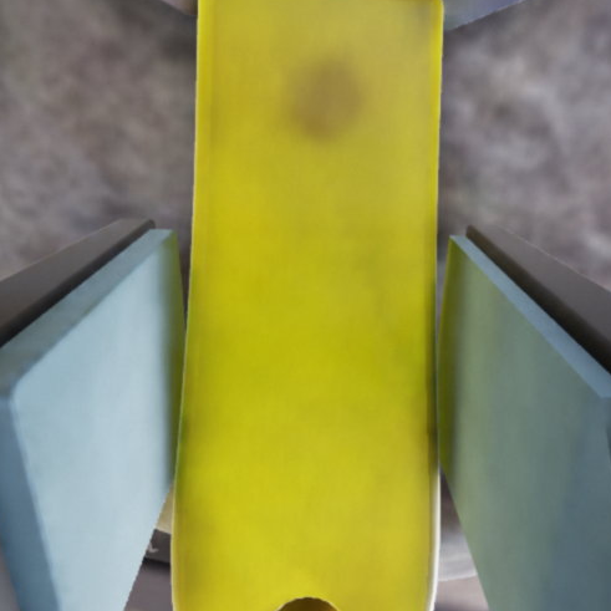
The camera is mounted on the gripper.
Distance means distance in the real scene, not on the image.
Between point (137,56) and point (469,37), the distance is 0.053 m.
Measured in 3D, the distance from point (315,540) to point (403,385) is 0.022 m.
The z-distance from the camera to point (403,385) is 0.060 m.
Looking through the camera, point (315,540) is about 0.063 m away.
